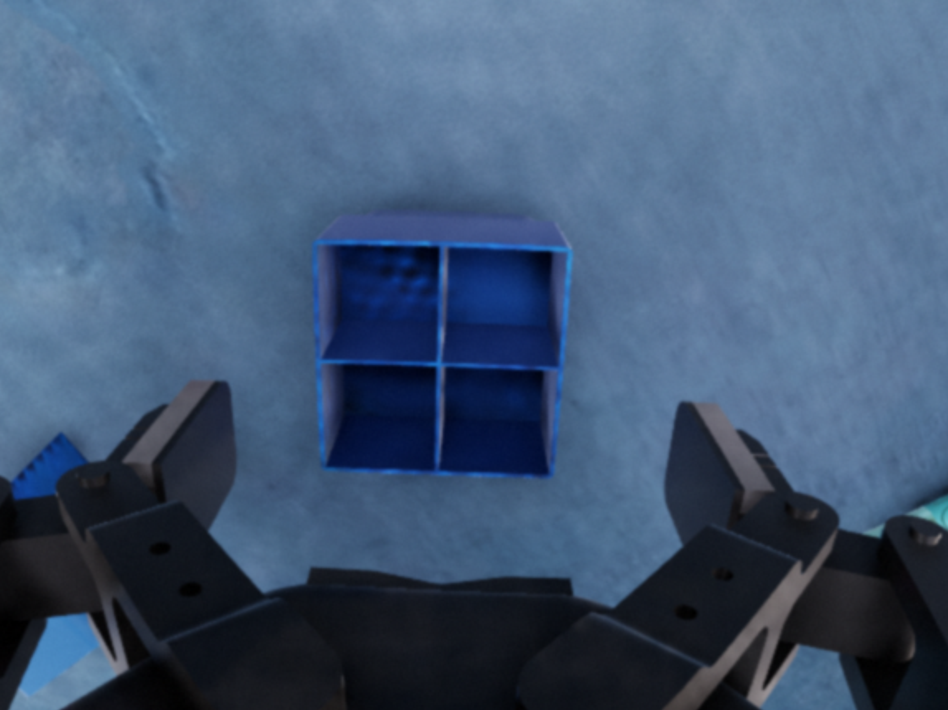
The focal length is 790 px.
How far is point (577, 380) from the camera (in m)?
0.266
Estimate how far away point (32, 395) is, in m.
0.265
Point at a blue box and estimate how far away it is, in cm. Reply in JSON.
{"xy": [431, 307], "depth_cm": 23.0}
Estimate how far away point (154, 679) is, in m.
0.071
